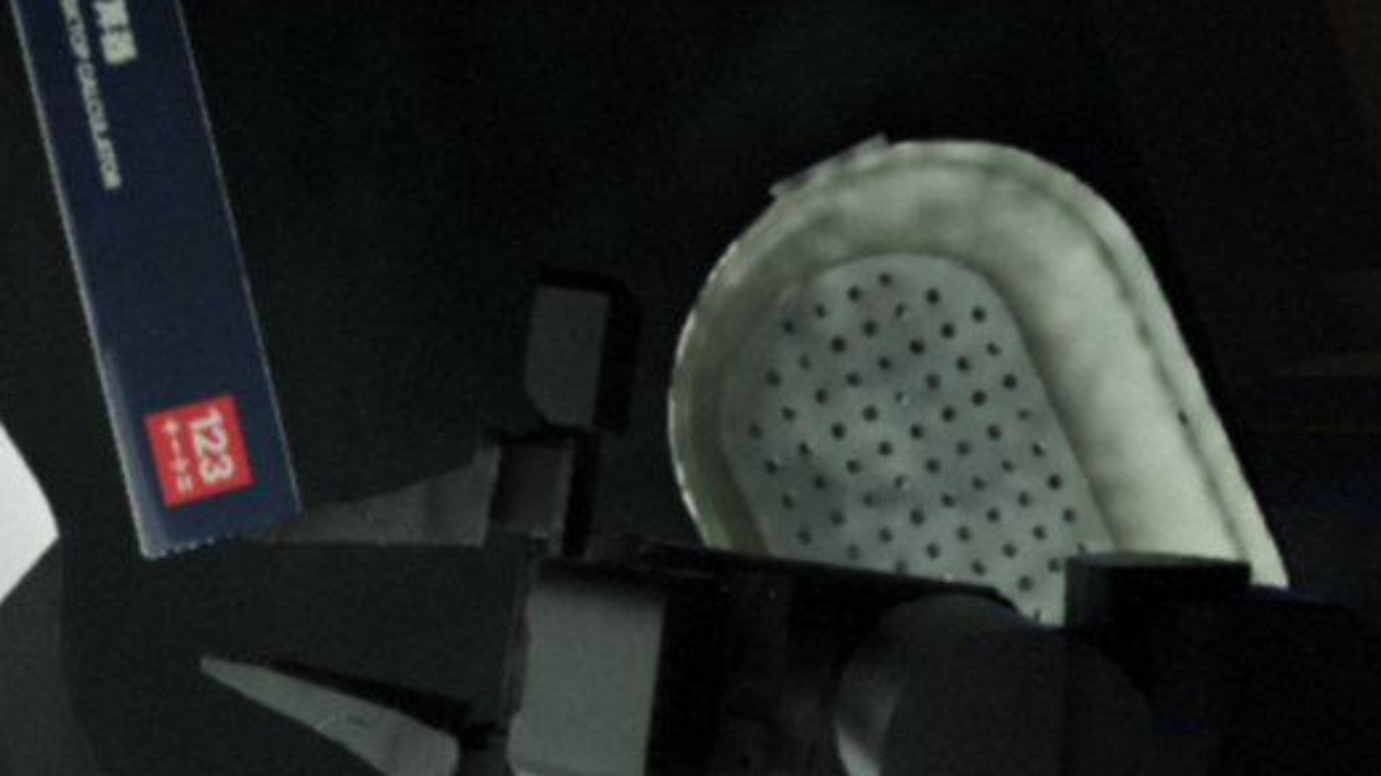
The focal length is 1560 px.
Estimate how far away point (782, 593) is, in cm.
38.1
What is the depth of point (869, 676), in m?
0.337
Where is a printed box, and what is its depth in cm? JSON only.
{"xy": [187, 418], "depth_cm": 37.8}
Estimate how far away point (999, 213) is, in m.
0.645
